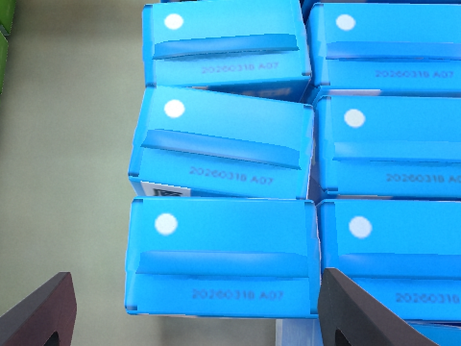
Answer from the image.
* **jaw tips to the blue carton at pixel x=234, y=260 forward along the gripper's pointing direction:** 2.6 centimetres
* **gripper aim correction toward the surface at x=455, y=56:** Right by 9.7 centimetres, then up by 3.9 centimetres
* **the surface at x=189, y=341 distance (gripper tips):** 13.7 centimetres
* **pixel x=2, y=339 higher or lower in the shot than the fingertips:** Lower
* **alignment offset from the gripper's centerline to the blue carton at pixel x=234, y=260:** Right by 1.2 centimetres, then down by 1.3 centimetres
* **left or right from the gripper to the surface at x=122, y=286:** Left
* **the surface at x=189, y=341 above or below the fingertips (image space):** Below
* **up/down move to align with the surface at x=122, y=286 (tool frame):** Down by 9.5 centimetres
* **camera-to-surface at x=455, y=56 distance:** 16.6 centimetres
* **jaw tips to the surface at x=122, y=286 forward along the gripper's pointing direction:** 9.6 centimetres
